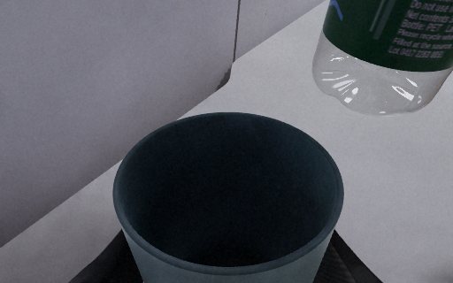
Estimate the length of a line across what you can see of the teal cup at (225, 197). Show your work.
True size ≈ 6.7 cm
Edges: (112, 197), (344, 197)
Size in pixels = 344 - 112 = 232 px
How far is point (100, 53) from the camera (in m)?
0.226
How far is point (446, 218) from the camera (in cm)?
24.5
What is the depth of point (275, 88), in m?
0.364
